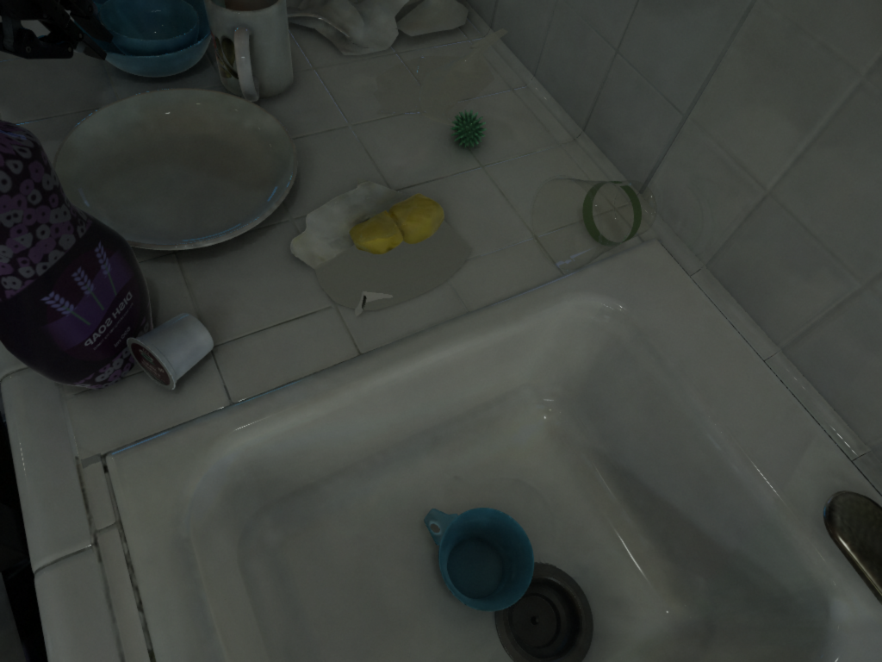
From the image, the width of the blue cup at (474, 565) is estimated at four inches.
The maximum extent of the small white cup at (158, 347) is roughly two inches.
Between the small white cup at (158, 347) and the blue cup at (474, 565), the one closer to the camera is the small white cup.
Side to side, the width of the clear cup at (567, 239) is about three inches.
In real life, the clear cup at (567, 239) is about five inches long.
